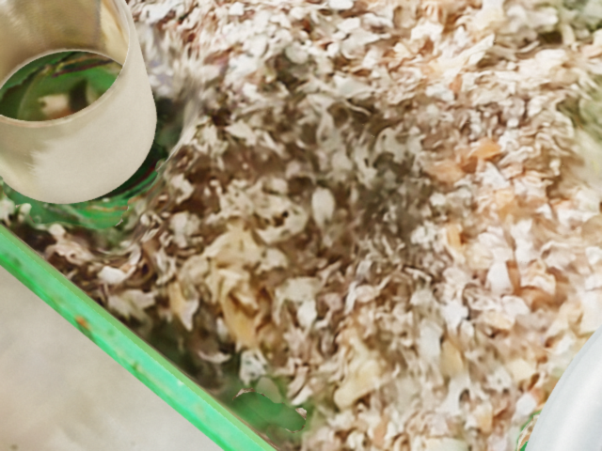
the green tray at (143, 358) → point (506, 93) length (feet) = 0.7
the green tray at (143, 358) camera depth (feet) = 3.9
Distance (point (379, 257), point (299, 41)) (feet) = 0.4
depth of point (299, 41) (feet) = 4.1
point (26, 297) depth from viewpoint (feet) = 4.1
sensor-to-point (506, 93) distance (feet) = 4.0
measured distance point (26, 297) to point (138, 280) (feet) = 0.2
